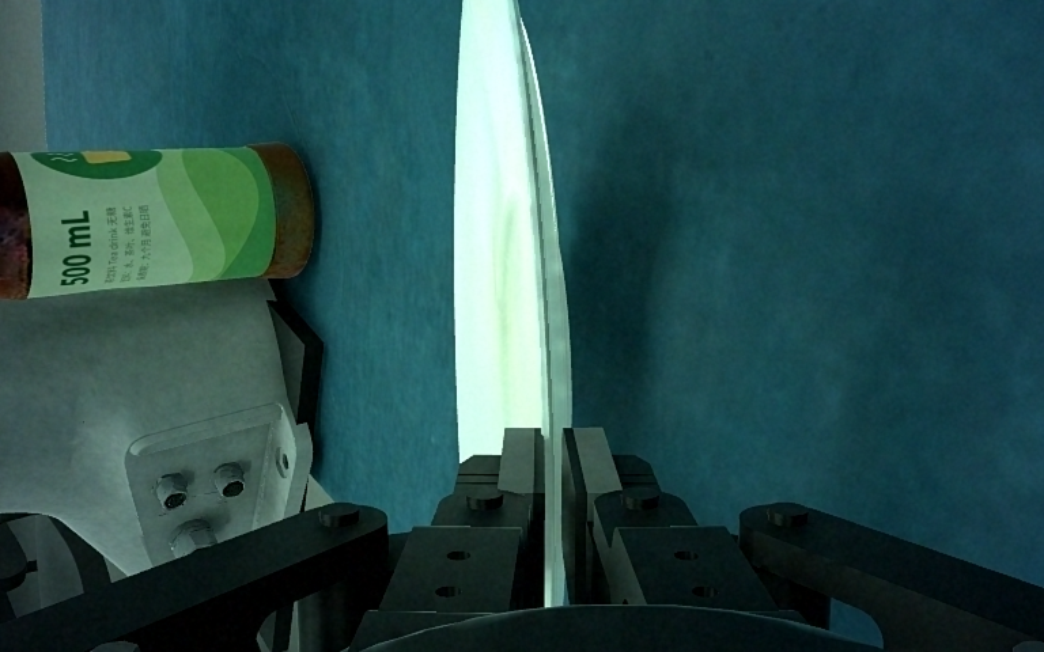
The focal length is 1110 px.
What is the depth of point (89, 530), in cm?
57.7
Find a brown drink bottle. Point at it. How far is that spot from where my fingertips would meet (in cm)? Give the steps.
Where the fingertips would meet: at (553, 497), depth ~ 18.4 cm
Brown drink bottle: at (268, 213), depth ~ 52.9 cm
Ahead = object depth - fingertip depth = 52.9 - 18.4 = 34.5 cm
Right of the fingertips ~ -12.6 cm
Down from the fingertips ~ -8.2 cm
Straight-line distance = sqrt(ahead**2 + right**2 + down**2) = sqrt(34.5**2 + (-12.6)**2 + (-8.2)**2) = 37.6 cm
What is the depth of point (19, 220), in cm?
46.6
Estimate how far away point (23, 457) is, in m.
0.52
